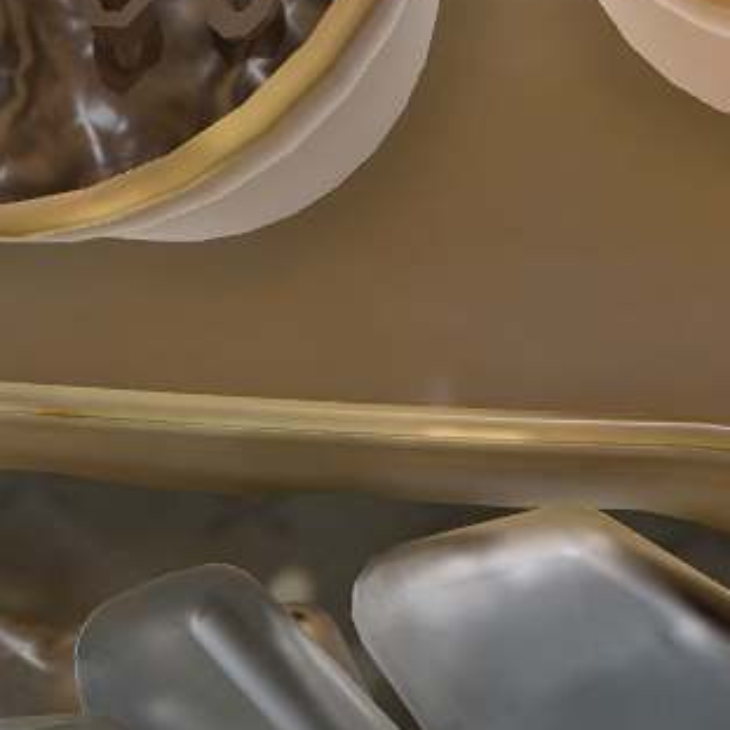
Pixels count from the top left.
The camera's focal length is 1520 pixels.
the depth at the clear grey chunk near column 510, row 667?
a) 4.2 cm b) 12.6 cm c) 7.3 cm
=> b
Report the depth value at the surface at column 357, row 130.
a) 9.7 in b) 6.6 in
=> b
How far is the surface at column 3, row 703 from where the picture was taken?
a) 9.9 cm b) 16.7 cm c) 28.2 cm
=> b
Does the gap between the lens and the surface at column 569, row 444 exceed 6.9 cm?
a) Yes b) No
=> a
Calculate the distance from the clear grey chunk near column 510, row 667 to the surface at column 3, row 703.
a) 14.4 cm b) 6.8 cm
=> b
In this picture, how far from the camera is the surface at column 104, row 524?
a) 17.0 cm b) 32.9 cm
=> a
